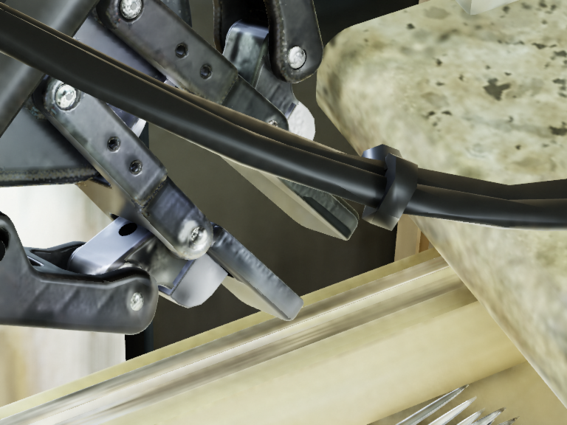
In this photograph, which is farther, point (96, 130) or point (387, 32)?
point (387, 32)

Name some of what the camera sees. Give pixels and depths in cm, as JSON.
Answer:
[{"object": "fork", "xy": [446, 399], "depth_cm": 77.7}]

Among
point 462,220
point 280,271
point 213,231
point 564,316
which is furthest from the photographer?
point 280,271

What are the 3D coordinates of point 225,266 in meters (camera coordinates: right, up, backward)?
(-0.014, -0.013, -0.524)

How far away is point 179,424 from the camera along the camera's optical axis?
727mm

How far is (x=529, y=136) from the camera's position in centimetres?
72.9

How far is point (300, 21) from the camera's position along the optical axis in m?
0.516

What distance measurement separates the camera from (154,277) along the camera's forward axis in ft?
1.680

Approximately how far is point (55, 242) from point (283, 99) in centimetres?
28.6

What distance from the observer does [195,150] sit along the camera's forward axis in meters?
0.798

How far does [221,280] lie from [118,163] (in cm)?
5.6

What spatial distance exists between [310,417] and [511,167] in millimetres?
121

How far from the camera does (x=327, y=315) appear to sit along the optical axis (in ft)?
2.475

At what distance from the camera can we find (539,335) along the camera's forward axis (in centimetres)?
68.5

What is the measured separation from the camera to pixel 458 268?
723 millimetres

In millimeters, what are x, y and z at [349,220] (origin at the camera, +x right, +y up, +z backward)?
(17, -2, -544)

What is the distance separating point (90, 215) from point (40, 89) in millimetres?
327

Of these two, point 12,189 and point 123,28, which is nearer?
point 123,28
